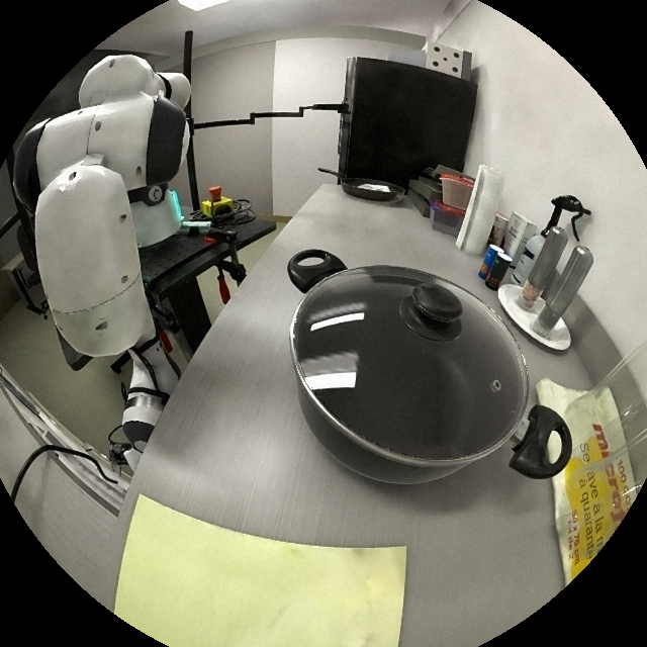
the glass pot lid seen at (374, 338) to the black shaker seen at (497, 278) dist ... 49 cm
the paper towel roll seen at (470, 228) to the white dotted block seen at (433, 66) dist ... 103 cm
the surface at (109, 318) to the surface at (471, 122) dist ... 158 cm
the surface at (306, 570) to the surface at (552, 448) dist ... 35 cm
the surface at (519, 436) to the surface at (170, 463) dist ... 35 cm
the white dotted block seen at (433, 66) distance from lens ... 66 cm
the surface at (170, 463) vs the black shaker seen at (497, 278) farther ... The black shaker seen at (497, 278)
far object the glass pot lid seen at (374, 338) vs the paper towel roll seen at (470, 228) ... The paper towel roll
